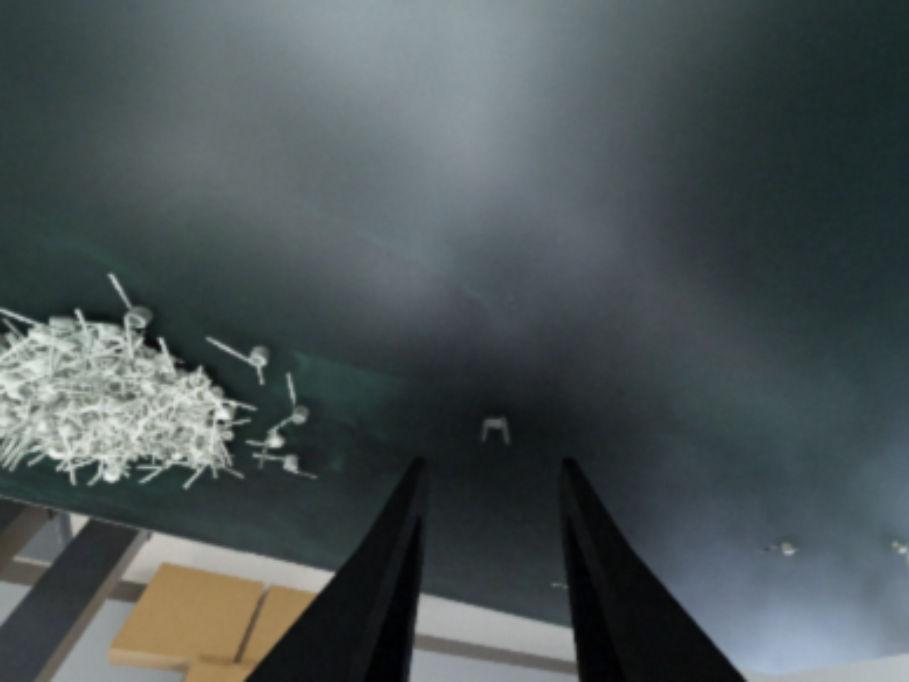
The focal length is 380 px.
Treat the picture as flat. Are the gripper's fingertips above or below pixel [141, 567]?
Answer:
Above.
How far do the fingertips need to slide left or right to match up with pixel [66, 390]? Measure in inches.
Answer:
4.9 inches left.
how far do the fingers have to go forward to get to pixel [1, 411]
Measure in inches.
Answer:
0.5 inches.
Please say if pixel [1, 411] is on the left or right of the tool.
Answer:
Left.
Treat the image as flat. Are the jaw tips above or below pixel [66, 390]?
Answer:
Below.
